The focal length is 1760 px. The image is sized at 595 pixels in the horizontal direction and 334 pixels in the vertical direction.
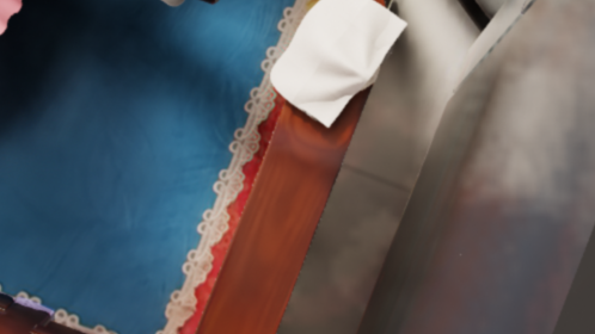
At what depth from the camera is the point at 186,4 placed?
6.689 feet

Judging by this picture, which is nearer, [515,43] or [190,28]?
[515,43]

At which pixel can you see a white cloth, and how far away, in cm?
(323, 65), 176.5 cm

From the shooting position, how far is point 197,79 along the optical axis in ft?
6.676

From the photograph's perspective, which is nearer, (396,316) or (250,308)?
(396,316)

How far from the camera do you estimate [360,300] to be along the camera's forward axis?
2.435 metres

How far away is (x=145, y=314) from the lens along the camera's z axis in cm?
201.6

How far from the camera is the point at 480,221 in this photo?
1.157 metres

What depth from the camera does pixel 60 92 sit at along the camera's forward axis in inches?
80.17

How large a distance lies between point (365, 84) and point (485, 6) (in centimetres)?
56.5

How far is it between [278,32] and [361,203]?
0.471m

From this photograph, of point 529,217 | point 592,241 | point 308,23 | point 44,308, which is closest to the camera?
point 592,241

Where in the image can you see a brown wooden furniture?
(313, 172)

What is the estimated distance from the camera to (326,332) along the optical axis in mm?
2434

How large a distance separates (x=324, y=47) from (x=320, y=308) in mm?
747

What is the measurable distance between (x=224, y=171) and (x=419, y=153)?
487 mm

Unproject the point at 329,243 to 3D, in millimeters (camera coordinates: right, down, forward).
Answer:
(44, 107, 2439)

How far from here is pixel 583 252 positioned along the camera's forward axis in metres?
0.666

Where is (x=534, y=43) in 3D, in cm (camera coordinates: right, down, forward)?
(17.4, -9.1, 129.3)
